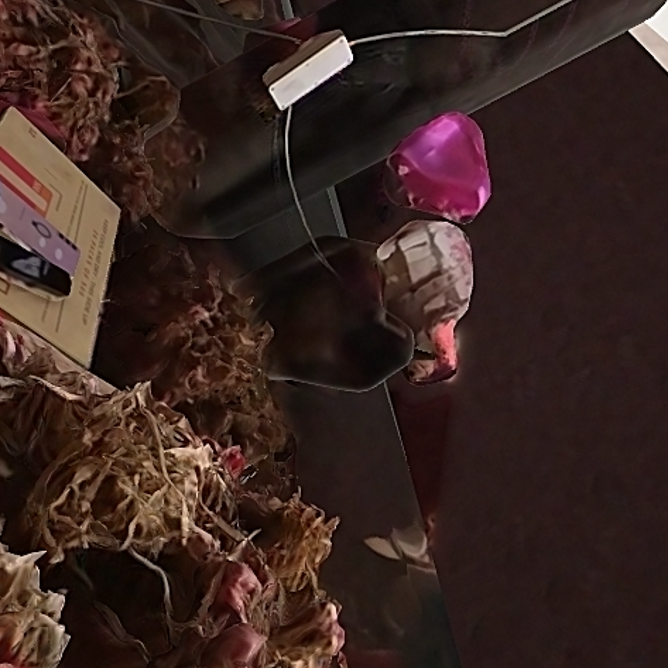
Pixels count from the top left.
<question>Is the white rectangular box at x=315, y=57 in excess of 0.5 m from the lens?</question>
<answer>yep</answer>
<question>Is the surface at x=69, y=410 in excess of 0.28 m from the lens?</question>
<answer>yep</answer>
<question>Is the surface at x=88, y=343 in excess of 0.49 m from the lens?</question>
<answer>yep</answer>
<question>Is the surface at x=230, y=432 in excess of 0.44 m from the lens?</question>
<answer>yep</answer>
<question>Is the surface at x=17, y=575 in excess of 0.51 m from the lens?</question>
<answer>nope</answer>
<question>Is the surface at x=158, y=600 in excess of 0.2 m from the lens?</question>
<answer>yep</answer>
